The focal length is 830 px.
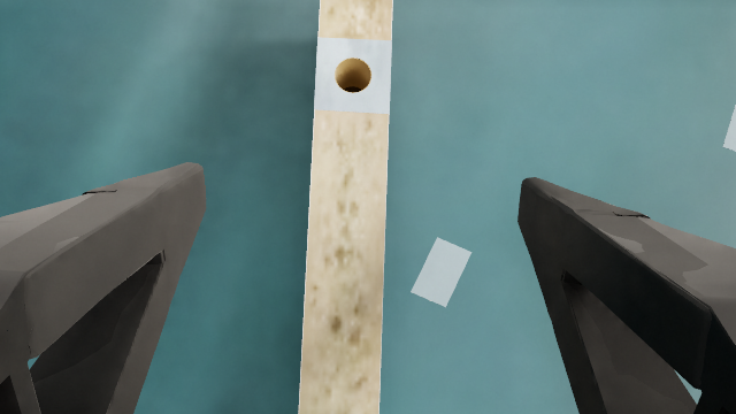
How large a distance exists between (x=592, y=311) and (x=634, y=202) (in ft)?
0.322

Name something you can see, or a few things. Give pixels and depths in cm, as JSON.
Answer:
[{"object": "wooden board", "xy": [350, 139], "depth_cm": 17.7}]

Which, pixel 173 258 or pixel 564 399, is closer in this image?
pixel 173 258

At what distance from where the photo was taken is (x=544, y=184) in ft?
0.520

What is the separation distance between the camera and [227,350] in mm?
221

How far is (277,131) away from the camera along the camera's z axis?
23.3cm

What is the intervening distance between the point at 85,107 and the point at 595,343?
0.525ft

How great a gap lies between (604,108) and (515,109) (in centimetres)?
2.6

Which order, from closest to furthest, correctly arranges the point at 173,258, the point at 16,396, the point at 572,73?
the point at 16,396
the point at 173,258
the point at 572,73

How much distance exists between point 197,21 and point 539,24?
0.100 metres

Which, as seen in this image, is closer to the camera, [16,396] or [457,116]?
[16,396]

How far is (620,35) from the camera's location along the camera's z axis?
242mm

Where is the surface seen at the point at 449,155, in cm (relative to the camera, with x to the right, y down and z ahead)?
(2.3, -1.4, 23.3)

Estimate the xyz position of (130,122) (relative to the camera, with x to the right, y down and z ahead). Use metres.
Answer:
(-0.067, -0.024, 0.233)

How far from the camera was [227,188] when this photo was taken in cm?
23.0

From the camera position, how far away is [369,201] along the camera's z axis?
0.174m

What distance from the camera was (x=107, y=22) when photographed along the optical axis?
0.239 meters

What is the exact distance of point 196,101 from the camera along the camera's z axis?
23.5 centimetres
